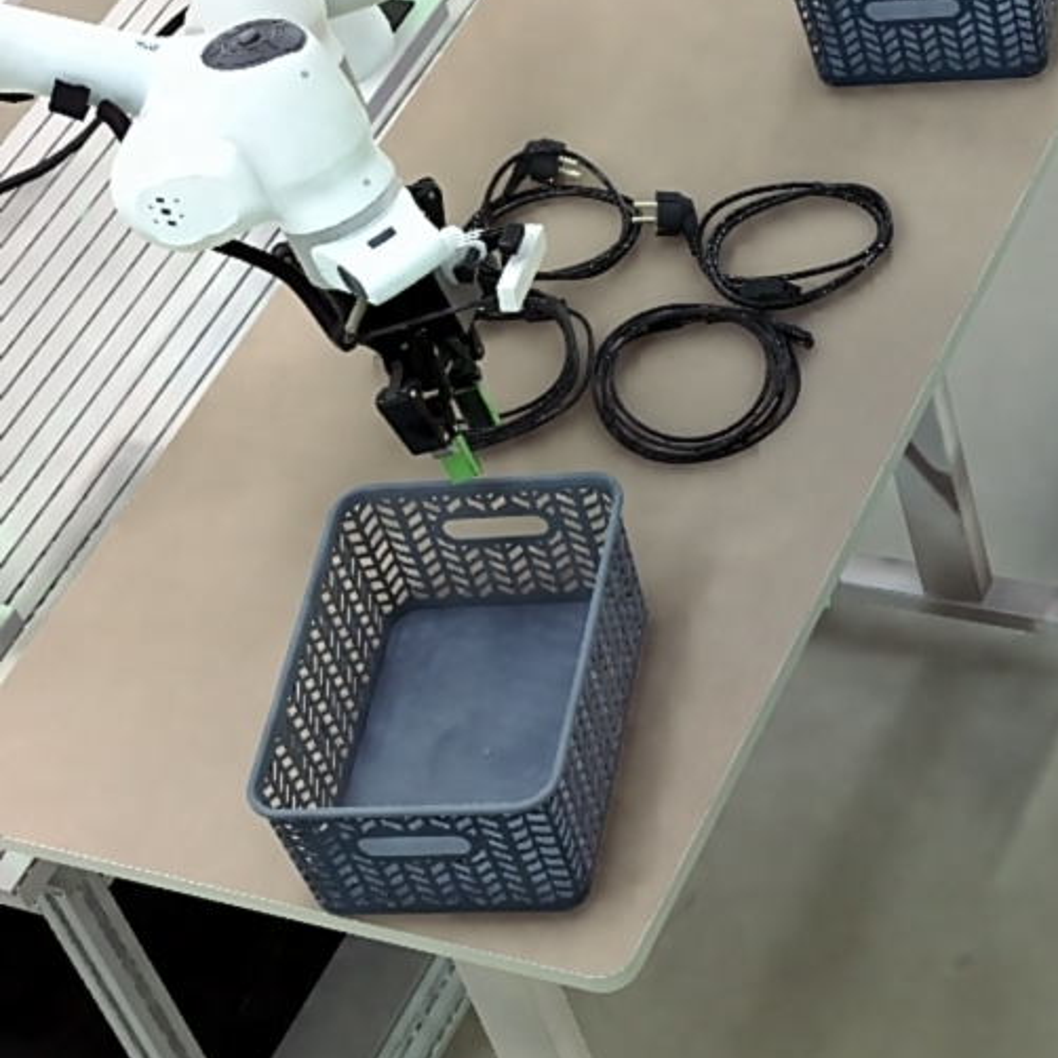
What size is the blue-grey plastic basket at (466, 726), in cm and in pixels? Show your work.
Physical span ≈ 32.4 cm
Opposite edges: (404, 914), (494, 476)
Span in pixels = √((494 - 404)² + (914 - 476)²) = 447 px
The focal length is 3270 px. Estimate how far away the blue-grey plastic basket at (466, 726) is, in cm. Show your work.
Depth = focal length × physical span / span in pixels = 3270 × 32.4 / 447 = 237.0 cm
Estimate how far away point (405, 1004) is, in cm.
320.1
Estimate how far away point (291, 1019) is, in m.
3.192
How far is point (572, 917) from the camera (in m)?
2.239
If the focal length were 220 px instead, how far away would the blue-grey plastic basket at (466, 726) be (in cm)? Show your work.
Depth = focal length × physical span / span in pixels = 220 × 32.4 / 447 = 15.9 cm
